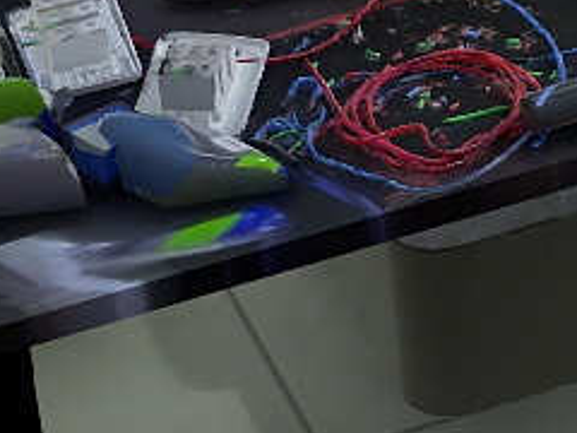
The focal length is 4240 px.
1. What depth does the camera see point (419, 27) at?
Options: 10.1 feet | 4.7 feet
10.1 feet
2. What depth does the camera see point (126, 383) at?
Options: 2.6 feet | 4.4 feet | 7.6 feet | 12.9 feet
12.9 feet
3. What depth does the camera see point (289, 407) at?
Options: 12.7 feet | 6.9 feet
12.7 feet
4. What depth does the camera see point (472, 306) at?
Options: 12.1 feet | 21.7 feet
12.1 feet
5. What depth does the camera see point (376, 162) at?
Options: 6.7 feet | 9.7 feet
9.7 feet
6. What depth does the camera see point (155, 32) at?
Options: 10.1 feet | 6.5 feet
10.1 feet
